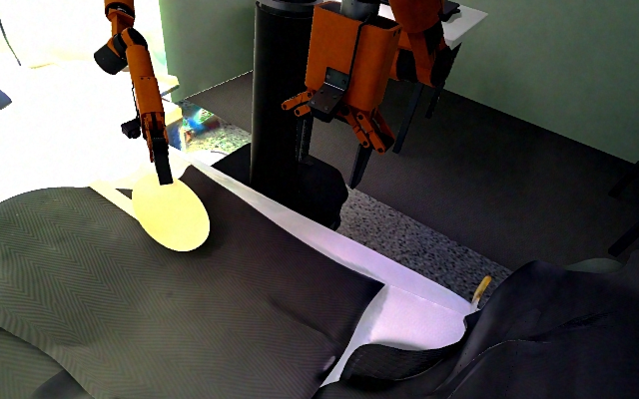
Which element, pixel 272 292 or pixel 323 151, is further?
pixel 323 151

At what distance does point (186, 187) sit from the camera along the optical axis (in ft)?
2.12

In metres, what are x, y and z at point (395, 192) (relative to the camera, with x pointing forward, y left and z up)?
(2.013, -0.419, 0.041)

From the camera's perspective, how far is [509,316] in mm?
448

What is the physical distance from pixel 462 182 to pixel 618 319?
6.239 feet

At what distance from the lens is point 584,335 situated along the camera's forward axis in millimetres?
364

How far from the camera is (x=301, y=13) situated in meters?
0.85

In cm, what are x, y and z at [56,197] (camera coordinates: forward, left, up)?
(66.7, 47.8, 0.5)

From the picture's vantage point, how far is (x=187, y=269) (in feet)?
1.96

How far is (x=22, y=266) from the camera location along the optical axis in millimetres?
550

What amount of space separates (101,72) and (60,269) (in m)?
1.35

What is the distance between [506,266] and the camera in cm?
173.1

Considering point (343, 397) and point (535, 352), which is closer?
point (535, 352)

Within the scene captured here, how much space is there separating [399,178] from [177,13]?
1550 mm

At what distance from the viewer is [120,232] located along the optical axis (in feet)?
2.07

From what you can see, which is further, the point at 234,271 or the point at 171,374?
the point at 234,271

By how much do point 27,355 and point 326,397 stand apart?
0.39 metres
